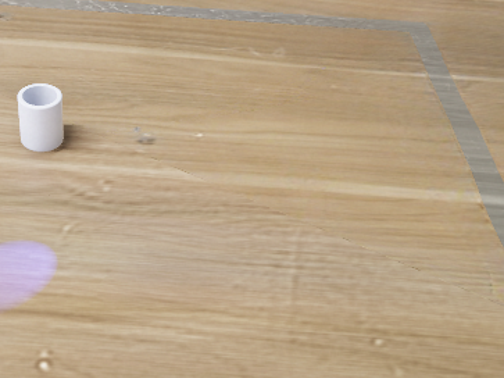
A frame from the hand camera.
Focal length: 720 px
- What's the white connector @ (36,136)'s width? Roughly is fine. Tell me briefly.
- The white connector @ (36,136) measures 3 centimeters across.
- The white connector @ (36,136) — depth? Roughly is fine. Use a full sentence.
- As far as I can tell, the white connector @ (36,136) is 55 centimeters from the camera.
